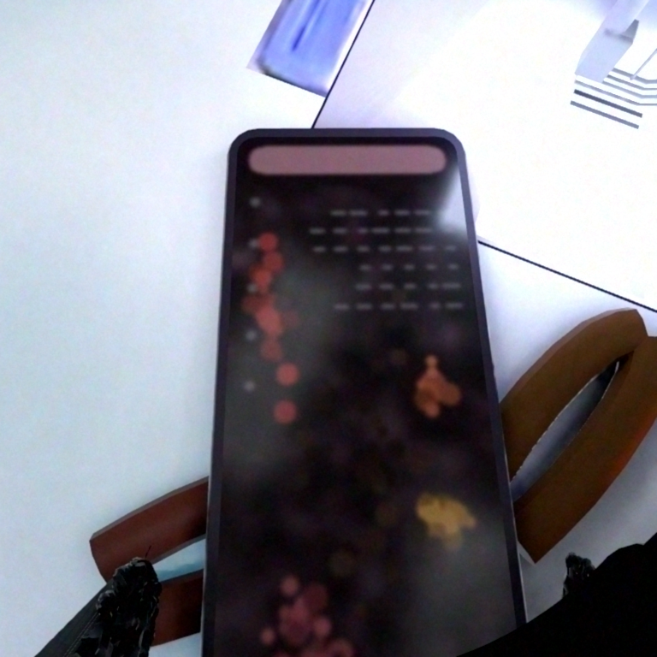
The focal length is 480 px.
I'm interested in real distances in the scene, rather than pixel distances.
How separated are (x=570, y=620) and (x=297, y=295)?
0.402 feet

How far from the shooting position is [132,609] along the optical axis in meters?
0.096

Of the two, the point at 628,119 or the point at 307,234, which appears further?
the point at 628,119

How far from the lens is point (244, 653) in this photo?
0.107m

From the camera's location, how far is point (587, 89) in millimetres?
168

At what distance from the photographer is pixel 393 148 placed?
0.150 meters

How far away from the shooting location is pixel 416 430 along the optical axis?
0.404 feet

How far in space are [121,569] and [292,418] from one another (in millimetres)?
49

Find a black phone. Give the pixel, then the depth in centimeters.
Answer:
(342, 551), 11.4 centimeters

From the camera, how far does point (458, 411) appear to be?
4.92 inches

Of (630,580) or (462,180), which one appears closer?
(630,580)

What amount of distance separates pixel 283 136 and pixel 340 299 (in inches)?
2.29

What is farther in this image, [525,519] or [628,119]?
[628,119]

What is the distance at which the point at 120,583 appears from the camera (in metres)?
0.093

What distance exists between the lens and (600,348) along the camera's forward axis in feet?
0.449

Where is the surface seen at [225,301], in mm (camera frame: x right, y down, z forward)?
(-29, -8, 133)

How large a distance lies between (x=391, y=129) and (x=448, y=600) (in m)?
0.134

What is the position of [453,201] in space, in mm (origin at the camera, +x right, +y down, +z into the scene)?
(38, -39, 145)
